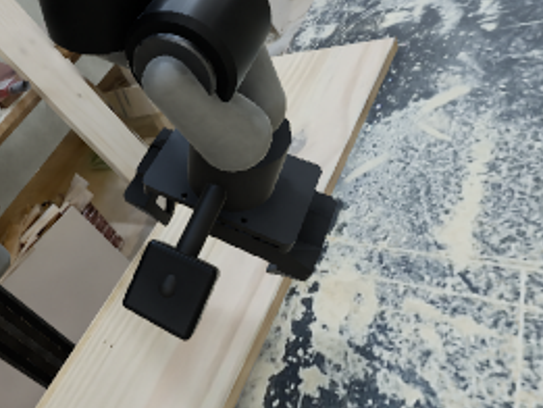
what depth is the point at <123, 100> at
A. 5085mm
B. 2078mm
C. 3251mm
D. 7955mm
B. 2078mm
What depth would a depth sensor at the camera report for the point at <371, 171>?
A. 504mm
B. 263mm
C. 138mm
A. 504mm
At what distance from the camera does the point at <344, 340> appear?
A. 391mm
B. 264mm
A. 391mm
